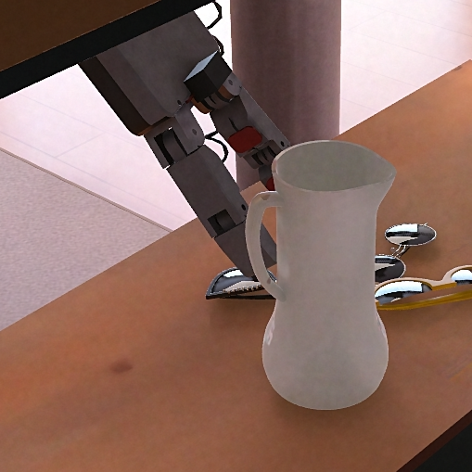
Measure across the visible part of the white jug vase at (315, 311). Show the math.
Real size ~ 21.8 cm
Edge pixels: (311, 408), (323, 140)
Apparent size = sqrt((323 - 311)**2 + (408 - 140)**2) = 268 px
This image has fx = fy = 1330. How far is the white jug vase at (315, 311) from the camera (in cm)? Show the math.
Depth = focal length * real size / apparent size = 1330 * 21.8 / 268 = 108.2 cm
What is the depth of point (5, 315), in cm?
267.7
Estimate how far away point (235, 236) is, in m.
1.145
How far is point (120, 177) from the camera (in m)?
3.119
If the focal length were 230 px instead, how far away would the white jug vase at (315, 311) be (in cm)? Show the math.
Depth = focal length * real size / apparent size = 230 * 21.8 / 268 = 18.7 cm
